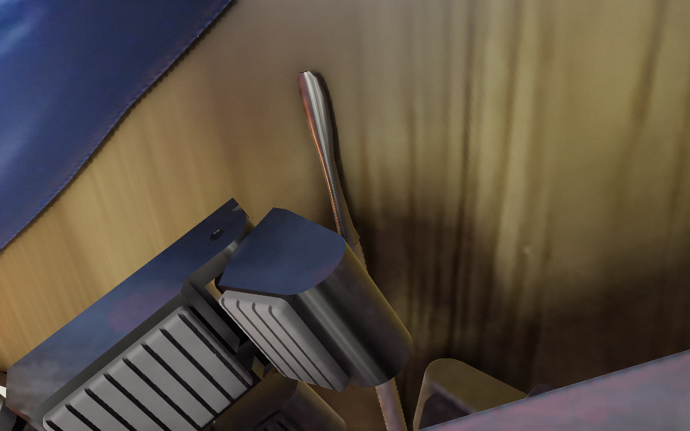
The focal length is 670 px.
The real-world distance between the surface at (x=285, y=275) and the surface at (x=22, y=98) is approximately 9 cm.
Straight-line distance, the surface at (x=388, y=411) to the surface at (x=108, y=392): 10 cm.
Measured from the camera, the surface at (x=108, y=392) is 11 cm away.
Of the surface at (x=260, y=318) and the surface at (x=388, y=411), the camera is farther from the surface at (x=388, y=411).
